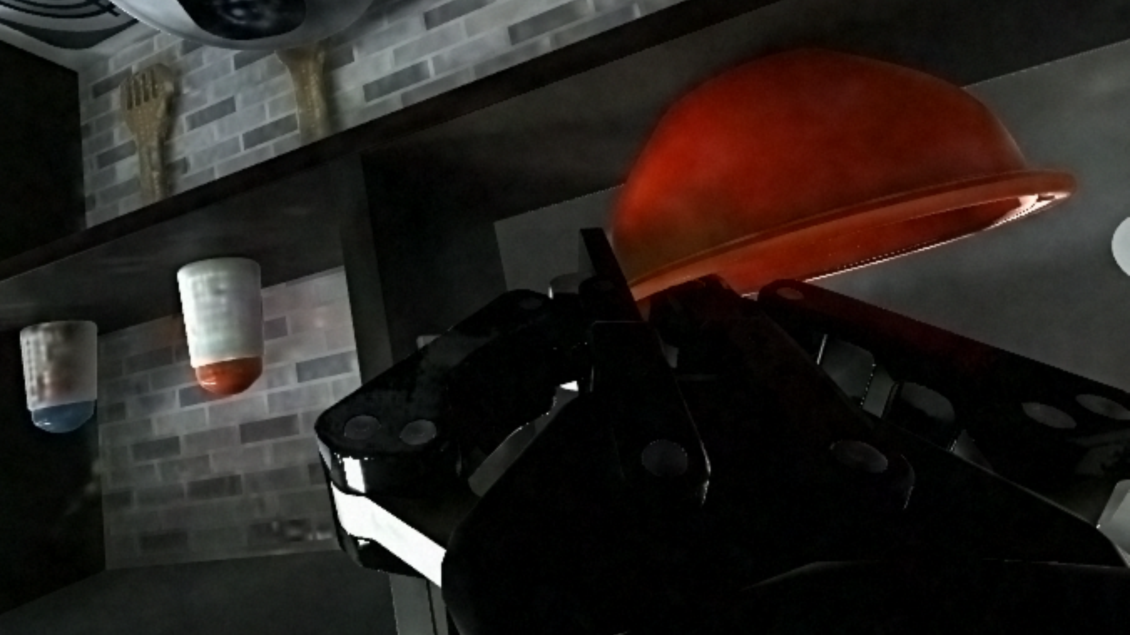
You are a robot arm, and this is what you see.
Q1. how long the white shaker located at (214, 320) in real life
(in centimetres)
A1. 6.1 cm.

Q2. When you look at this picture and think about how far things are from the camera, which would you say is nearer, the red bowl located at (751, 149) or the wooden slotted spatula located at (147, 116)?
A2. The red bowl.

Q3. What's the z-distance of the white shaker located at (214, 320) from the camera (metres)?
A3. 0.234 m.

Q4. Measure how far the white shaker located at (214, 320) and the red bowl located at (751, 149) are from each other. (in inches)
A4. 8.6 in.

